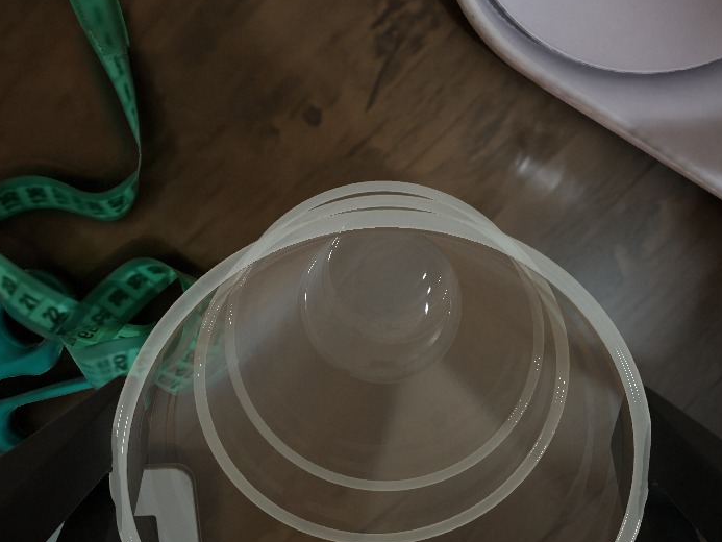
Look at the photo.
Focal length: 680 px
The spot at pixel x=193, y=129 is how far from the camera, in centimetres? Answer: approximately 27.5 cm
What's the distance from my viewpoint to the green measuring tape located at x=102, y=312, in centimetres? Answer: approximately 27.4 cm
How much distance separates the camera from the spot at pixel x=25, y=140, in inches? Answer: approximately 10.9 in
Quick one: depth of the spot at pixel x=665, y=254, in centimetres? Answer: approximately 27.9 cm
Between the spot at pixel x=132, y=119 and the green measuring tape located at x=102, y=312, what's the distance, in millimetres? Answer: approximately 77 mm
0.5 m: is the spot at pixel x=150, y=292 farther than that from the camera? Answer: no
